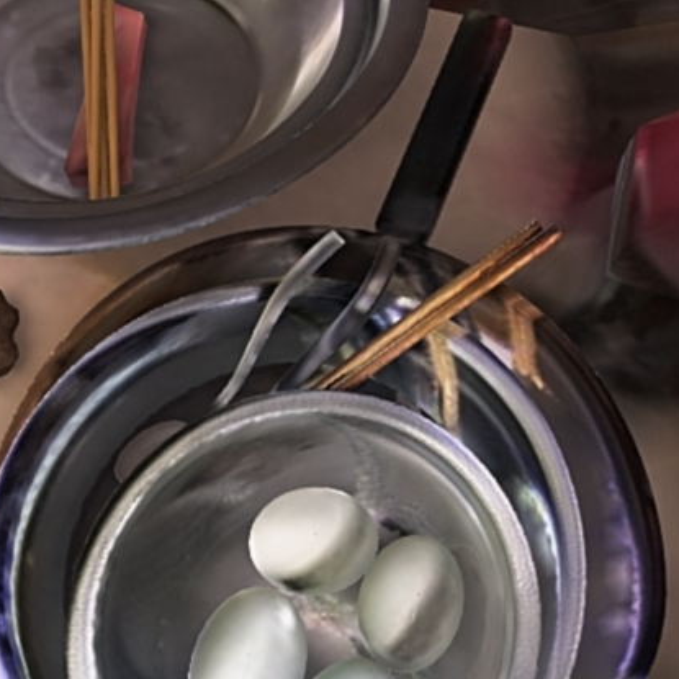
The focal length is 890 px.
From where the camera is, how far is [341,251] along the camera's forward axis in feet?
1.368

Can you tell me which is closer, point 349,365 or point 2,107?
point 349,365

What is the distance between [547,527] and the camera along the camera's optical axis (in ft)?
1.176

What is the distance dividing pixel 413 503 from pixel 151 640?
120 millimetres

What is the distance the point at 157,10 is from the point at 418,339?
1.111ft

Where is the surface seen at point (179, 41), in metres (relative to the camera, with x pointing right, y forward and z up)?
(-0.101, 0.589, 0.191)

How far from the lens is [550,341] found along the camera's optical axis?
0.393 meters

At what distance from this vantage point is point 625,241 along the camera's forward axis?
50.4cm

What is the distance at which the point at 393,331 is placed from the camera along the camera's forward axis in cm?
38.3

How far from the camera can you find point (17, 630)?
35.0 centimetres

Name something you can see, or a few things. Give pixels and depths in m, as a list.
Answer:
- dark grey utensil [383, 278]: 0.384 m

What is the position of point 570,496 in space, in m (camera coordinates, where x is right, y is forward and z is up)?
(0.094, 0.352, -0.064)

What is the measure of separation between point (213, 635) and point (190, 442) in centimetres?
7.4

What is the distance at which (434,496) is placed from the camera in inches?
14.86

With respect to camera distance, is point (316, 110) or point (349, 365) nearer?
point (349, 365)

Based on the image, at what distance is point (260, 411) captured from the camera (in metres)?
0.356

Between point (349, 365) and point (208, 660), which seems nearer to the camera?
point (208, 660)

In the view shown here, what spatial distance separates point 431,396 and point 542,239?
3.61 inches
